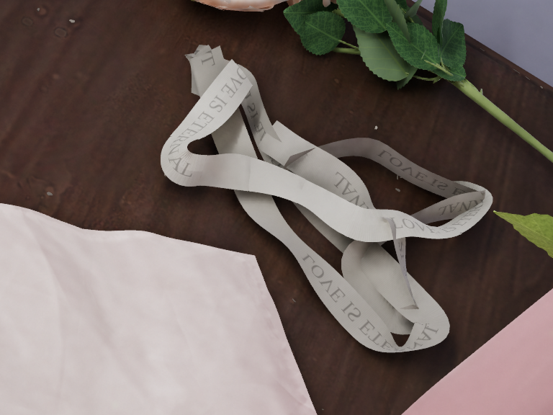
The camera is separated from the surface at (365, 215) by one hundred eighteen centimetres.
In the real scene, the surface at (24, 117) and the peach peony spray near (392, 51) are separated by twenty-eight centimetres, point to point.
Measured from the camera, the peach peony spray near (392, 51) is one hundred twenty-nine centimetres away.
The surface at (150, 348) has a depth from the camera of one hundred eight centimetres.
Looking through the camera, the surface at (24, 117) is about one hundred fifteen centimetres away.
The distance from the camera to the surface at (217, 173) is one hundred sixteen centimetres.
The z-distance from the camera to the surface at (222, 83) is one hundred eighteen centimetres.
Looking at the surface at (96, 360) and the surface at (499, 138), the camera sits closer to the surface at (96, 360).
